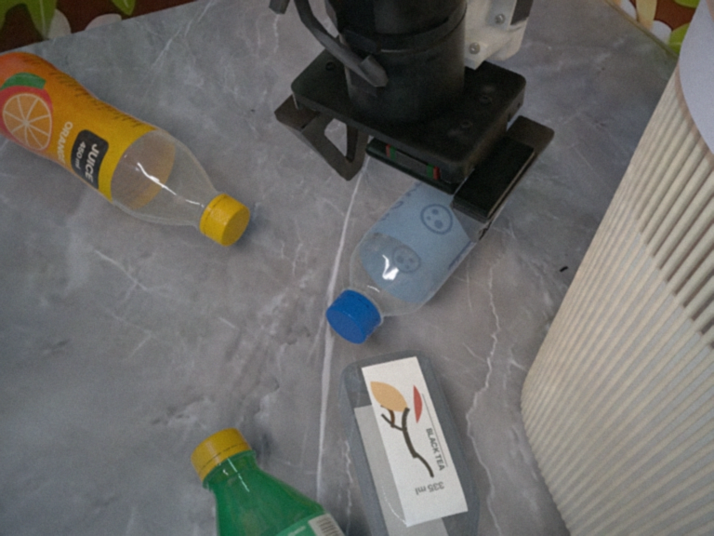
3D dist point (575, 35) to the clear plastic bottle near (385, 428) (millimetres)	464
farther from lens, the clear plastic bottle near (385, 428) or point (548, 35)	point (548, 35)
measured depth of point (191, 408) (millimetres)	404
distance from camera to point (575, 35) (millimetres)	646
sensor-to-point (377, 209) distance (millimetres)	504
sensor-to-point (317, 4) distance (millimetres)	638
